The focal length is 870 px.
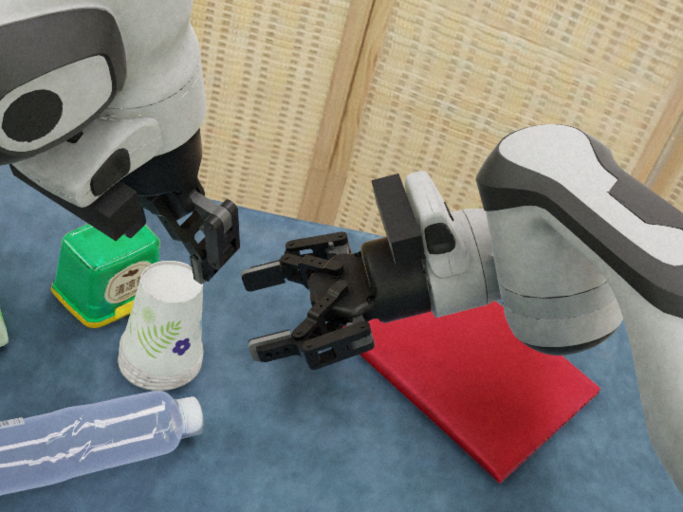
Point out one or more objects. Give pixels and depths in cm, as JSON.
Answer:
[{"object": "translucent plastic bottle", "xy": [75, 429], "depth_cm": 66.8}]

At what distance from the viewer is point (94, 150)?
51.9cm

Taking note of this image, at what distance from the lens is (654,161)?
1.108 m

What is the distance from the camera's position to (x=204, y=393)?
2.598 ft

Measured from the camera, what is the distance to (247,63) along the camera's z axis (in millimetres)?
1270

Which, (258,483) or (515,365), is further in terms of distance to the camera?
(515,365)

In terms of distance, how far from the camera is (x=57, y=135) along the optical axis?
460 mm

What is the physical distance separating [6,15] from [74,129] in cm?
7.0

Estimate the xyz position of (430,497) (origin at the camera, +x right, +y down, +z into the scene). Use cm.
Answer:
(7.8, 21.2, 76.3)

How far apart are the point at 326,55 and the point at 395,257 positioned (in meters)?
0.626

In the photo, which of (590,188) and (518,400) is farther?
(518,400)

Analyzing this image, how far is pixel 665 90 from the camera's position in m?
1.064

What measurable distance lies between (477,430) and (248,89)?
0.683m

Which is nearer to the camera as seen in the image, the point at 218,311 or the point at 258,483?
the point at 258,483

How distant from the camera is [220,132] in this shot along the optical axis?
1.345 m

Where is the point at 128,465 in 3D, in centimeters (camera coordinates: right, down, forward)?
(-17.5, 17.2, 71.7)

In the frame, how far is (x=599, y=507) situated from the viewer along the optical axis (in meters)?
0.799

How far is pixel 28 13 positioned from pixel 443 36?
0.826m
